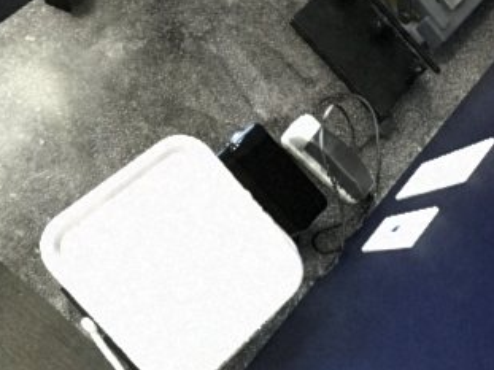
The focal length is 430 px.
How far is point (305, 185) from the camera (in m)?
0.616
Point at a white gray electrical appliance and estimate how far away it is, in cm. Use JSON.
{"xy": [355, 172], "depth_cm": 67.5}
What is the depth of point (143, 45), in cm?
68.2
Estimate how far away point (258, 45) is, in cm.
73.6
